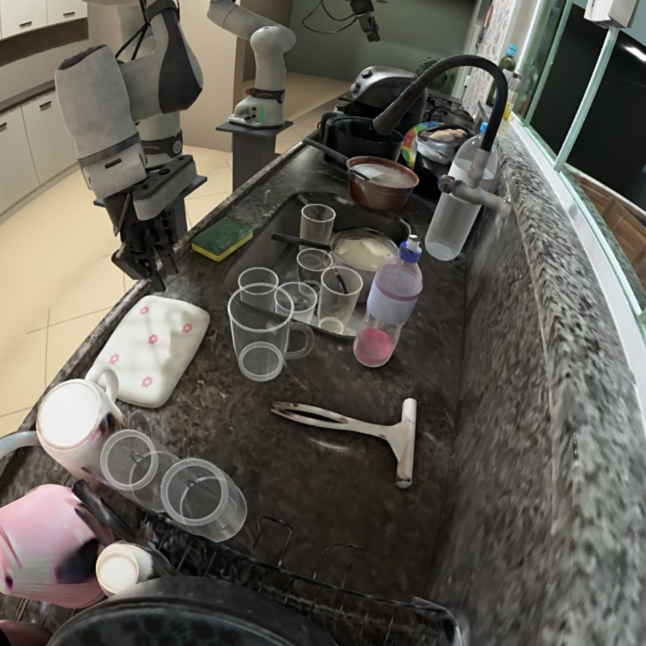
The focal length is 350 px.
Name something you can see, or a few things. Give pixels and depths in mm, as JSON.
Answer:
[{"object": "clear water bottle", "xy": [455, 231], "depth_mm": 692}, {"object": "white squeegee", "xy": [401, 447], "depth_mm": 433}, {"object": "copper red saucepan", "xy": [401, 182], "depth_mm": 878}, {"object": "white dish towel", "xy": [177, 327], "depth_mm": 532}, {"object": "black faucet spout", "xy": [385, 119], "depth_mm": 506}]

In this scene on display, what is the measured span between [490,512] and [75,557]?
1.252 feet

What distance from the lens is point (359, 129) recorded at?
107.2cm

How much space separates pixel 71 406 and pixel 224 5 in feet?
4.429

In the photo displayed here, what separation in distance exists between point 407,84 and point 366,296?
2.502 feet

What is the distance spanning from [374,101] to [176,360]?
40.05 inches

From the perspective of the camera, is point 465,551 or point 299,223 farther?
point 299,223

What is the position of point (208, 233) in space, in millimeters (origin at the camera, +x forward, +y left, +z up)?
(672, 230, 179)

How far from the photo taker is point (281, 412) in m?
0.459

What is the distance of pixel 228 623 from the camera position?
0.450 ft

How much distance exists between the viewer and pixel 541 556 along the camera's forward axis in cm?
17.7

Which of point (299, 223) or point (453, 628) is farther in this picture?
point (299, 223)

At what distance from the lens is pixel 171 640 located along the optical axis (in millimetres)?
123

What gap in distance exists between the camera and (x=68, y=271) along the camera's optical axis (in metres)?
1.700

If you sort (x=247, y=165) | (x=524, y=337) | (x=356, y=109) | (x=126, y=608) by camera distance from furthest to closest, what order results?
1. (x=247, y=165)
2. (x=356, y=109)
3. (x=524, y=337)
4. (x=126, y=608)

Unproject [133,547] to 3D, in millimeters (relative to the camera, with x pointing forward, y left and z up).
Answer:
(239, 170, -199)

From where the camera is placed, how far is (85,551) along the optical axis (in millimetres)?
217

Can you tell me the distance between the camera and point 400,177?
0.899 meters
